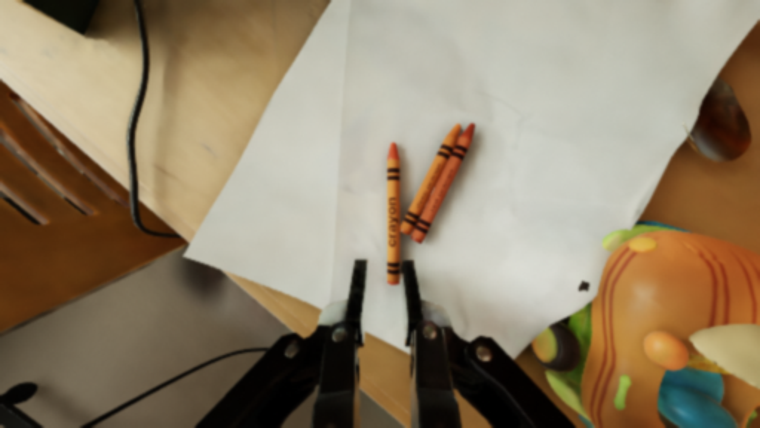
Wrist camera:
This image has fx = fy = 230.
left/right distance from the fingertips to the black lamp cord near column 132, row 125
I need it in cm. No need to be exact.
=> From here, 16 centimeters to the left.
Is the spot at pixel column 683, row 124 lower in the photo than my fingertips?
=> No.
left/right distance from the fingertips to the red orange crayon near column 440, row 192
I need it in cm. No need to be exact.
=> From here, 3 centimeters to the right.
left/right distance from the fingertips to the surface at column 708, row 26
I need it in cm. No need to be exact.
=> From here, 18 centimeters to the right.
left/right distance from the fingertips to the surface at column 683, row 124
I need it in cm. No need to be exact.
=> From here, 16 centimeters to the right.
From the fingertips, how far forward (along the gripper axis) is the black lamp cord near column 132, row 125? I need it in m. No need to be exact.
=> I'd say 0.06 meters.
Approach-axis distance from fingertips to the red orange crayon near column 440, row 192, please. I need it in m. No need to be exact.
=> About 0.03 meters.
